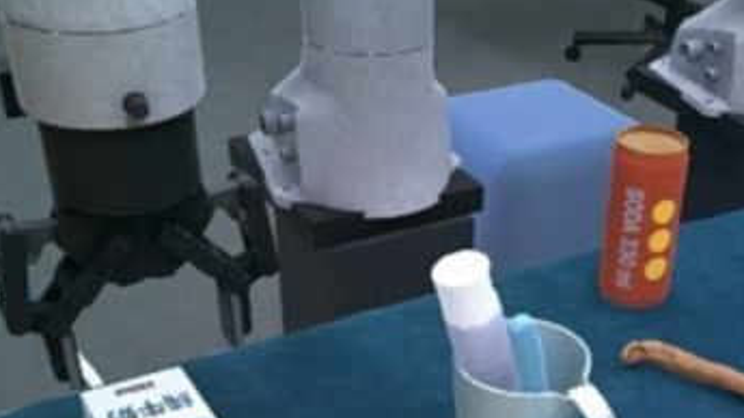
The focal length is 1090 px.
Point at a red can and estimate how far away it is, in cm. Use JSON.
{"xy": [639, 274], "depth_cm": 86.5}
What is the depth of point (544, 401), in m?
0.606
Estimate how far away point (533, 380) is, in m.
0.596
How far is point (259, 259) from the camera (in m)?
0.623
